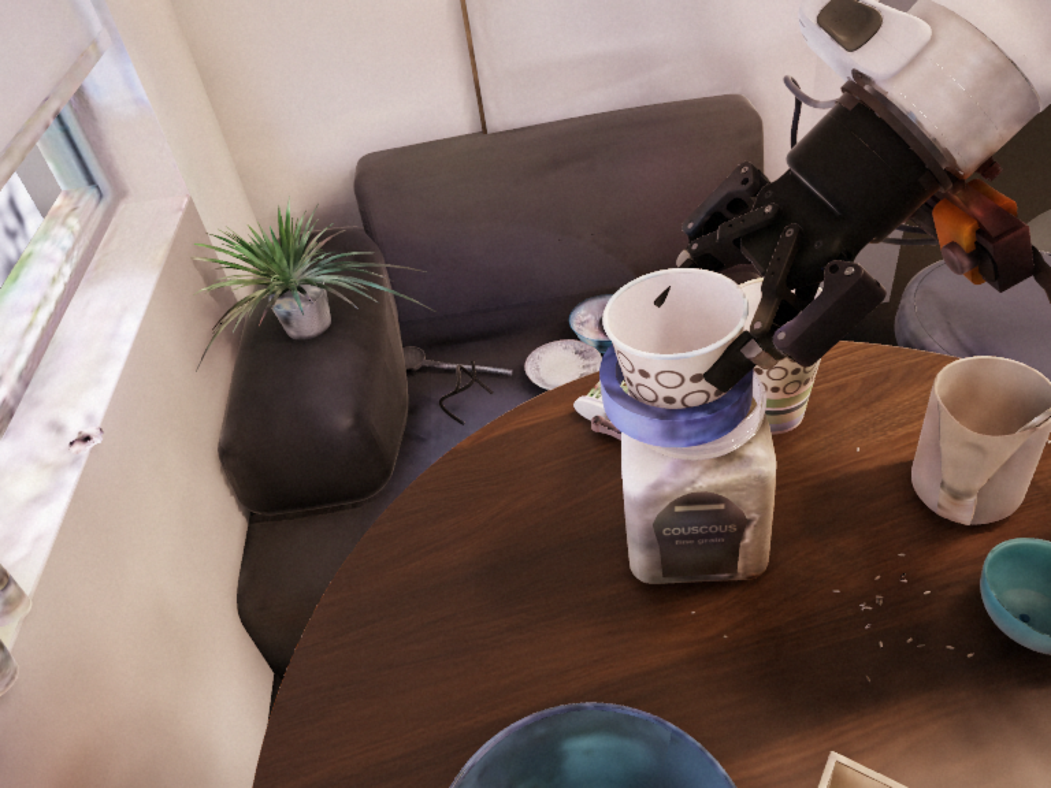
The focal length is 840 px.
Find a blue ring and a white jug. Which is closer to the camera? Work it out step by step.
Blue ring: pixel (710, 423), depth ≈ 50.9 cm
White jug: pixel (977, 446), depth ≈ 56.4 cm
Depths: 50.9 < 56.4
Closer: blue ring
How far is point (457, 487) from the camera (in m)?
0.725
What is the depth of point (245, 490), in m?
1.611
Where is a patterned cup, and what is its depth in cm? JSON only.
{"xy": [652, 375], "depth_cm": 49.7}
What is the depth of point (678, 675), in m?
0.571
